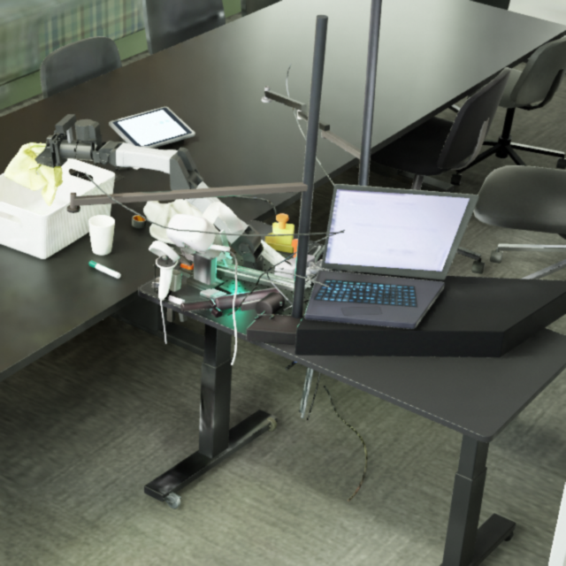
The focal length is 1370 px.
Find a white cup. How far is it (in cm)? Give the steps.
Pixel: (100, 222)
Edge pixels: (101, 215), (101, 255)
Apparent span = 255 - 215 = 40 px
Real span ~ 12.9 cm
Distance from the camera = focal length * real span / apparent span = 1370 * 12.9 / 40 = 441.8 cm
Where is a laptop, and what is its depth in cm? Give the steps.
Pixel: (431, 237)
Edge pixels: (328, 224), (462, 237)
Apparent span = sqrt((462 - 328)**2 + (237 - 224)**2) = 135 px
Real span ~ 38.9 cm
Distance from the camera = focal length * real span / apparent span = 1370 * 38.9 / 135 = 394.8 cm
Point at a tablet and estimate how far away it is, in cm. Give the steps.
Pixel: (144, 125)
Edge pixels: (119, 139), (182, 122)
Apparent span = sqrt((182 - 119)**2 + (139 - 122)**2) = 65 px
Real span ~ 24.6 cm
Distance from the camera = focal length * real span / apparent span = 1370 * 24.6 / 65 = 518.5 cm
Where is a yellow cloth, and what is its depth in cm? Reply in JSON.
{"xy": [23, 163], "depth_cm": 425.5}
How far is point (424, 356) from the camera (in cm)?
384.2
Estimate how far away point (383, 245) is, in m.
3.984
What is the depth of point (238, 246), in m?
4.142
